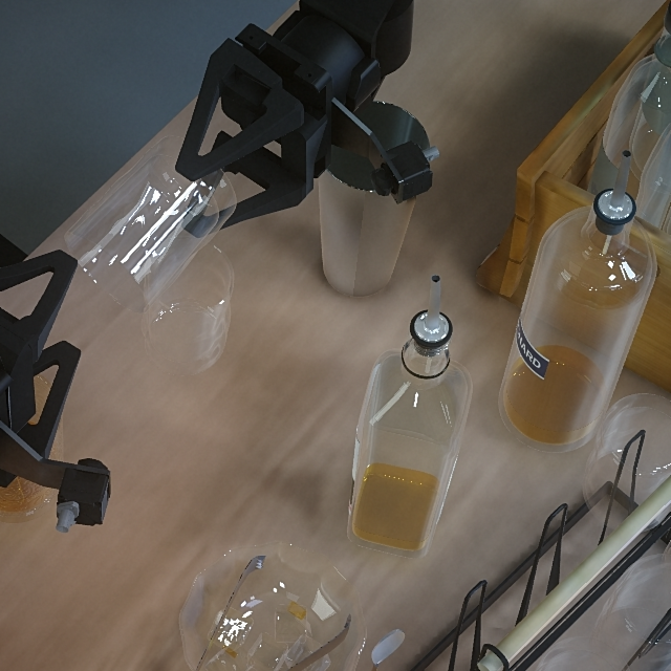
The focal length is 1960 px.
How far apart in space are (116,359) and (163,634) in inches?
9.03

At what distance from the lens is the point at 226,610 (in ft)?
4.423

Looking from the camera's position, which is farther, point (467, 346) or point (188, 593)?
point (467, 346)

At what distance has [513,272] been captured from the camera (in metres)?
1.497

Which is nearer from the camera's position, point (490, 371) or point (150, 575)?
point (150, 575)

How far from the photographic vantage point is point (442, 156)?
1621 millimetres

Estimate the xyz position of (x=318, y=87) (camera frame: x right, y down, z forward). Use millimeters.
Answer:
(-10, -148, 1172)

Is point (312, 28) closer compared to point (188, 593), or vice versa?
point (312, 28)

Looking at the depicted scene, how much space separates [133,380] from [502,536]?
30.3 cm

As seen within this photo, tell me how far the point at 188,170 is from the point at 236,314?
0.379m

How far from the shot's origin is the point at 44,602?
4.574 feet

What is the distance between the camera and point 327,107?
119.8 cm

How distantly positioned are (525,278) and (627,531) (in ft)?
1.033

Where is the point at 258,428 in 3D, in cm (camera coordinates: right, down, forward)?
(-5.8, 7.0, 147.8)

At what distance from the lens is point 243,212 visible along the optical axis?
1224 millimetres

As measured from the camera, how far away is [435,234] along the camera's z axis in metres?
1.580

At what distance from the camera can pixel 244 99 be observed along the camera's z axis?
46.22 inches
